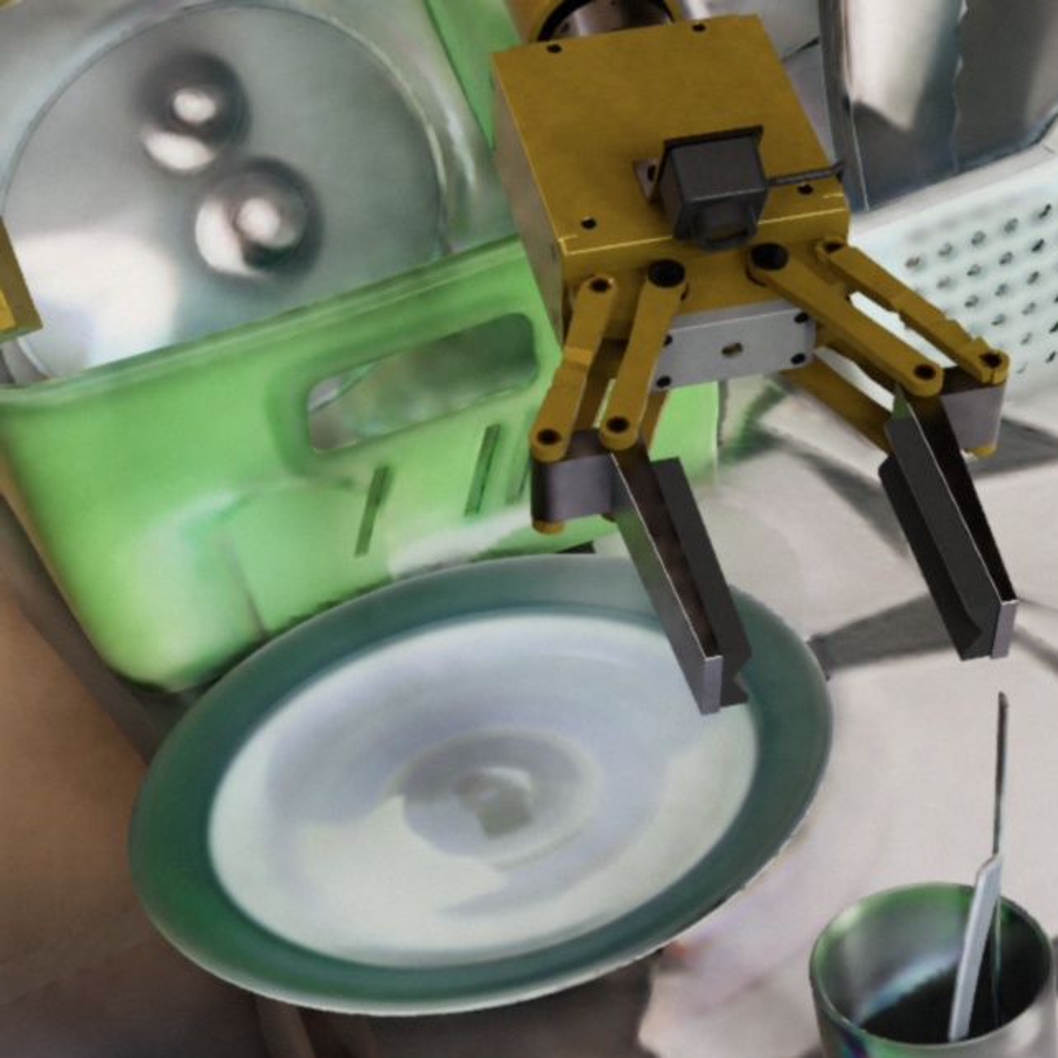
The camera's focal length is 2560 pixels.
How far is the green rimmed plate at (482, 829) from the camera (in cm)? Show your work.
Physical size ≈ 25.4 cm
Opposite edges: (130, 873), (830, 698)
Apparent size = √((830 - 130)² + (873 - 698)²) = 722 px
Depth = focal length · physical size / apparent size = 2560 · 25.4 / 722 = 90.1 cm
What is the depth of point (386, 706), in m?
0.99
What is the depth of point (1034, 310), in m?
1.08
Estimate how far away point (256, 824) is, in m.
0.94
